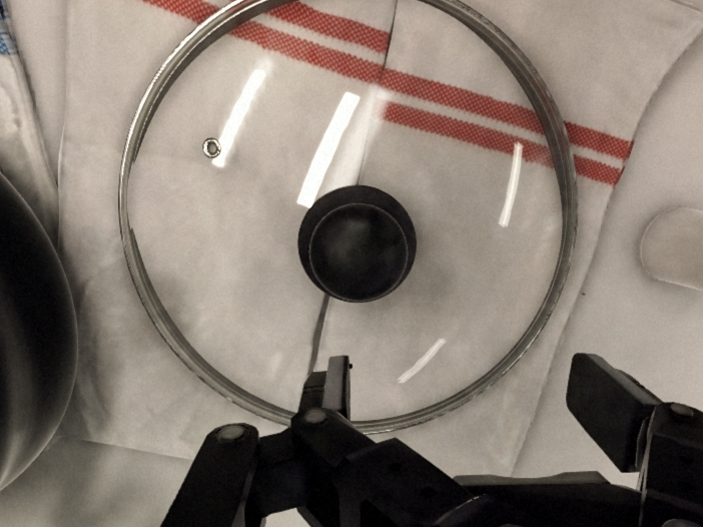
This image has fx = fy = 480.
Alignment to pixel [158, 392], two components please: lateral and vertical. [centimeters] Roughly 15.5 cm left and 6.5 cm down.
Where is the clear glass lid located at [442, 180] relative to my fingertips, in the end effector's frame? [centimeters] You'd move 0.8 cm right, 5.9 cm up and 9.0 cm forward.
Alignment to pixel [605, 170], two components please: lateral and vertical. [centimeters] Roughly 10.4 cm right and 6.2 cm up.
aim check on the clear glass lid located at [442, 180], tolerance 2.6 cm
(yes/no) No
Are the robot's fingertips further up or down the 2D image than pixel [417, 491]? The robot's fingertips are further up in the 2D image.
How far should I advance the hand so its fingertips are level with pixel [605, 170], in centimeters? 11.7 cm more.
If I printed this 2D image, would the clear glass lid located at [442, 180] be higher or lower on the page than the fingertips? In the 2D image, the clear glass lid located at [442, 180] appears higher than the fingertips.
